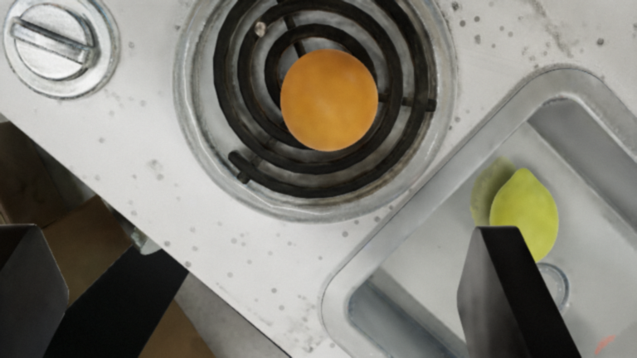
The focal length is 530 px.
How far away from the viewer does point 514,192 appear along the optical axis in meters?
0.308

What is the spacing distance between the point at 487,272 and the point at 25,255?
0.077m

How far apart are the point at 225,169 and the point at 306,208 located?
0.141 ft

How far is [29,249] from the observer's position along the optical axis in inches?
3.61

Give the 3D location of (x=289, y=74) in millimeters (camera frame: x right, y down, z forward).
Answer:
(-12, -42, 216)

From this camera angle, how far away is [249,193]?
10.05 inches

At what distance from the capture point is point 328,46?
0.248 m

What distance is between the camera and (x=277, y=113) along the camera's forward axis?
0.832 ft

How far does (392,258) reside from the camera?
344mm

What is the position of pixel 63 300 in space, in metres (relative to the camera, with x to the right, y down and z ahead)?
(-0.049, 0.024, 0.103)

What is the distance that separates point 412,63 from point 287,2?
6.2 centimetres

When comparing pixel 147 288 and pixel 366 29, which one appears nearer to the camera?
pixel 366 29

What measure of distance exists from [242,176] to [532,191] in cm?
16.8

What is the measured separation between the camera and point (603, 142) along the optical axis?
274mm

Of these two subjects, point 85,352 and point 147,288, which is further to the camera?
point 147,288

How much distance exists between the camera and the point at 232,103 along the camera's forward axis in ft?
0.801

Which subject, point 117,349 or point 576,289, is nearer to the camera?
point 576,289

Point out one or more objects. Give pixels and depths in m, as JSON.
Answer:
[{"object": "orange fruit", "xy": [318, 91], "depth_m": 0.205}, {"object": "stove knob", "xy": [65, 35], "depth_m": 0.241}]
